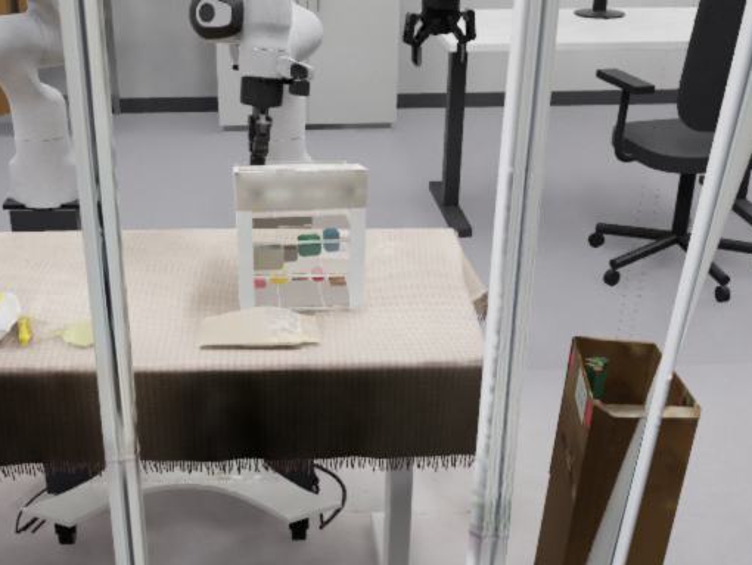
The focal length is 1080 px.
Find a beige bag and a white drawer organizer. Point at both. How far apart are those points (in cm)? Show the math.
Beige bag: pixel (217, 328), depth ≈ 173.1 cm
White drawer organizer: pixel (266, 199), depth ≈ 173.5 cm
Offset in the image plane ≈ 22.0 cm
Depth offset = 173.5 - 173.1 = 0.4 cm
Total distance = √(offset in the image plane² + depth offset²) = √(22.0² + 0.4²) = 22.0 cm
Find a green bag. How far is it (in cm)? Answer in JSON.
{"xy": [72, 335], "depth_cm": 172.5}
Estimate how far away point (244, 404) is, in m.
1.689
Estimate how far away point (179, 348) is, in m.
1.704
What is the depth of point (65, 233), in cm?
215.8
